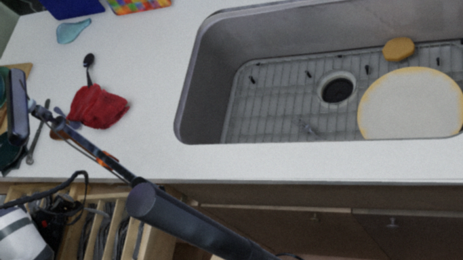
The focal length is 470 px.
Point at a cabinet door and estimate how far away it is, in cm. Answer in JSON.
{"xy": [322, 231], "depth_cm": 144.0}
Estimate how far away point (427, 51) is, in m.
1.30
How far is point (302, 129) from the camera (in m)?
1.31
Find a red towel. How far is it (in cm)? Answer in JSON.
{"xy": [103, 112], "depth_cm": 128.1}
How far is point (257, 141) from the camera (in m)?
1.40
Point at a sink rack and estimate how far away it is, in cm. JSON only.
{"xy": [367, 71], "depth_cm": 133.1}
